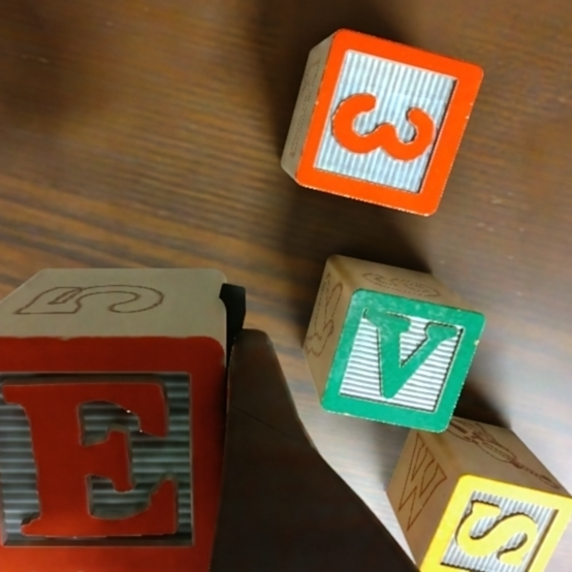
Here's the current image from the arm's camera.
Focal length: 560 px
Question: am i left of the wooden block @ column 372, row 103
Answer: Yes.

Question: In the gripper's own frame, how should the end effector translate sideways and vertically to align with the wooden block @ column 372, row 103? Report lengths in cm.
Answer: right 4.3, then up 2.9

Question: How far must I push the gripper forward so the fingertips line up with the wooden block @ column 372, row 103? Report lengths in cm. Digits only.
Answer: 4.6

